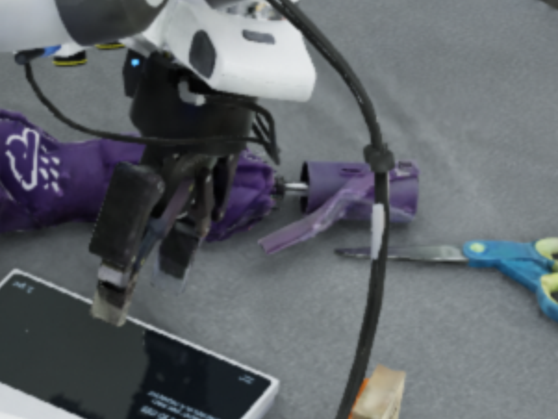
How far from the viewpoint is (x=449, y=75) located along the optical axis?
10.022 ft

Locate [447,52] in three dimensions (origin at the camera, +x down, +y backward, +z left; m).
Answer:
(-0.109, -3.075, -0.117)

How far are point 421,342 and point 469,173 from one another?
0.188m

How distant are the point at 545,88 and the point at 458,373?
1.077 ft

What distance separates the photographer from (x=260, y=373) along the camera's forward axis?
2746mm

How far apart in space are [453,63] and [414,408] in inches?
14.89

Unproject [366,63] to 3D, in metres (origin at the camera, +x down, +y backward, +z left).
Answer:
(-0.100, -3.053, -0.060)

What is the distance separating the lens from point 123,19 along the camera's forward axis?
2.144 meters

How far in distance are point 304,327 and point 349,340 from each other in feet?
0.098

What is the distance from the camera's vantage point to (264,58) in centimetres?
260.2

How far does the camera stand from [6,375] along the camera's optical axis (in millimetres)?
2716

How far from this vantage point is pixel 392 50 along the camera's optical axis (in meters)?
3.069

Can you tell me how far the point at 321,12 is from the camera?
10.161 feet

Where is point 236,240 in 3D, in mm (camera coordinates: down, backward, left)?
(20, -2879, 28)

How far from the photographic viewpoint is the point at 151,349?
9.029 ft

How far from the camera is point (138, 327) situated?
9.081 ft
